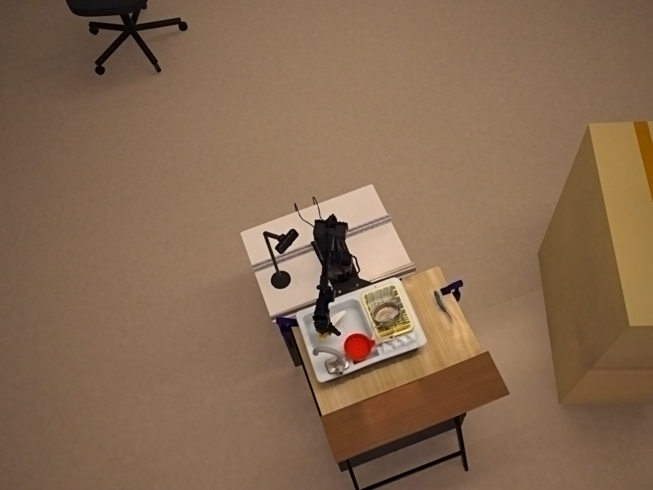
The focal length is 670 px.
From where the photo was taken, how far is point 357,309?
93.46 inches

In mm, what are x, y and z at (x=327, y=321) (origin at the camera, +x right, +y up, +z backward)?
(3, -247, -2145)

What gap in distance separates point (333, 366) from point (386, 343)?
0.640 feet

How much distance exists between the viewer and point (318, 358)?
2247 millimetres

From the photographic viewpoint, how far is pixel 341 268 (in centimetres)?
235.1

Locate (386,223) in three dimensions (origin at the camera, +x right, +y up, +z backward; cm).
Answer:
(23.3, 8.2, -257.7)

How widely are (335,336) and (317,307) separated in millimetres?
262

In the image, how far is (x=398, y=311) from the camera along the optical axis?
2272 millimetres

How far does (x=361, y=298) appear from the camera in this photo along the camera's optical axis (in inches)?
92.07

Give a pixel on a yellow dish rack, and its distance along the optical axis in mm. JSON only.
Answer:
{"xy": [401, 328], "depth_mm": 2301}

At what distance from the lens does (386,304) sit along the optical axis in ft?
7.66

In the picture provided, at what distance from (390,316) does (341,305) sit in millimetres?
179

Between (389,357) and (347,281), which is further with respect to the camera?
(347,281)

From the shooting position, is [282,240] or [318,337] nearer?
[282,240]

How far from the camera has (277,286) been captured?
248.6 centimetres

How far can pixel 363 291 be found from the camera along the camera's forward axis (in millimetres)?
2351

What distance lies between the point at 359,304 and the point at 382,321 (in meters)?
0.10
